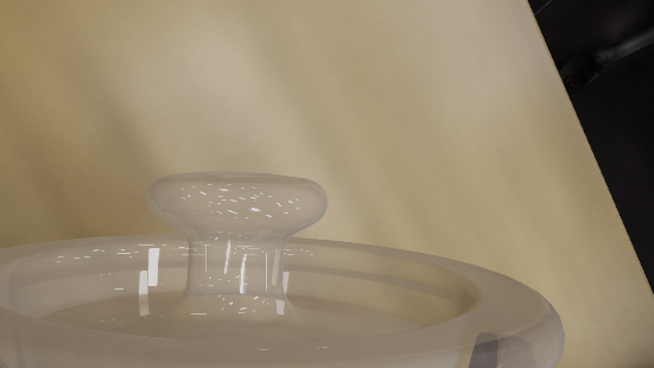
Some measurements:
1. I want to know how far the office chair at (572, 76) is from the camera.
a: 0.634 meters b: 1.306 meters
b
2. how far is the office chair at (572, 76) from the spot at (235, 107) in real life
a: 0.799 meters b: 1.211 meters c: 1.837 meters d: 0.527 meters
b
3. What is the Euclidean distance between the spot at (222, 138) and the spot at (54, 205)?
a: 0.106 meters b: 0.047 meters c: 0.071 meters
b
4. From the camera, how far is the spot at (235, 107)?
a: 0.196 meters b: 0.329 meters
a
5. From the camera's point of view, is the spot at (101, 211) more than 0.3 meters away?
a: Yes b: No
b
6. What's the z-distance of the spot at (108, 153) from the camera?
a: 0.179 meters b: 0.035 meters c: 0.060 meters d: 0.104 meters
a
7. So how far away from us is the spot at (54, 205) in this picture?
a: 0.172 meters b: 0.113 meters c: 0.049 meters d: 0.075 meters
a
